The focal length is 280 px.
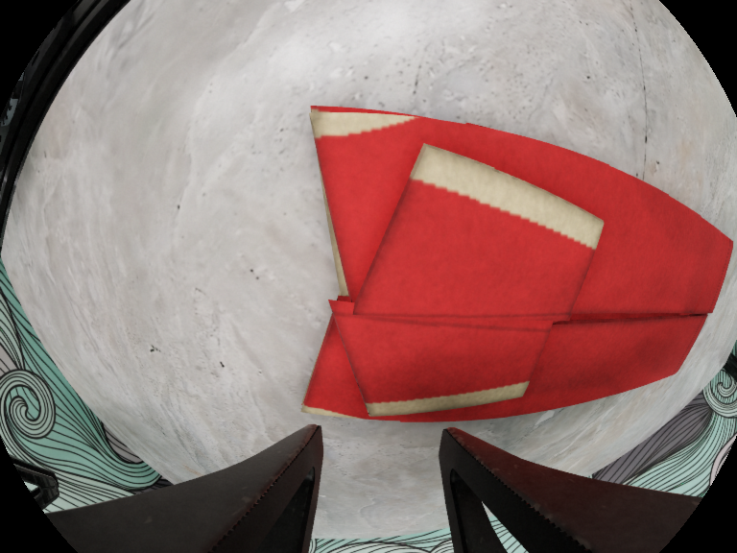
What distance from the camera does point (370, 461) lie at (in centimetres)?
19.7

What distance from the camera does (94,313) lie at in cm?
14.5

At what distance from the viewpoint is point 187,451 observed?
0.721 ft

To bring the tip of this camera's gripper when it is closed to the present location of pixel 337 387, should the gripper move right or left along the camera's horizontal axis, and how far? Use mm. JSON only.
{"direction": "left", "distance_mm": 21}

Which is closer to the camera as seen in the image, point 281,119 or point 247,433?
point 281,119

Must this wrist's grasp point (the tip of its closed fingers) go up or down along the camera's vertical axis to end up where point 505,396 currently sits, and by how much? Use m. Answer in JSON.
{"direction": "down", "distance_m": 0.022}

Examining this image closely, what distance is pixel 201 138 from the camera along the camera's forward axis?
100 millimetres

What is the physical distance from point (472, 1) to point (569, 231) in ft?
0.373

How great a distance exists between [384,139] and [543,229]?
76 millimetres

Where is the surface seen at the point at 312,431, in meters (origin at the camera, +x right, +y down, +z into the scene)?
(-0.015, 0.041, 0.064)

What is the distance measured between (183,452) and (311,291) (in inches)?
11.22

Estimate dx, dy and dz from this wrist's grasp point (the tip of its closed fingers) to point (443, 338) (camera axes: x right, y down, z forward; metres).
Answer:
(0.032, -0.021, 0.052)

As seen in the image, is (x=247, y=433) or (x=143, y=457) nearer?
(x=247, y=433)

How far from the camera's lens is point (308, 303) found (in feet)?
0.438

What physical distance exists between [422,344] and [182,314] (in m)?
0.138

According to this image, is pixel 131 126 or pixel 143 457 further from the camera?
pixel 143 457

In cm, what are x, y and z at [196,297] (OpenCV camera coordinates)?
(-9.7, 1.2, 13.4)

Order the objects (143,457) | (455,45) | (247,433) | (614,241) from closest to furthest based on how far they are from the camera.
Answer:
(455,45)
(614,241)
(247,433)
(143,457)

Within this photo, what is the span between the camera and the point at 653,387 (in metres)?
0.179

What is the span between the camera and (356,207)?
10.5 centimetres

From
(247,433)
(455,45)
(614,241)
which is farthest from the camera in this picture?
(247,433)

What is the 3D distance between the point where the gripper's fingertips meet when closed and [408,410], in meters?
0.081

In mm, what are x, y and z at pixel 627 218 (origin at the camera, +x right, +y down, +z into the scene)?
(139, -31, 100)

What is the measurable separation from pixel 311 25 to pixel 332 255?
0.105 meters

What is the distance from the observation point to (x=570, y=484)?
0.026m

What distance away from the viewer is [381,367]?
0.433ft
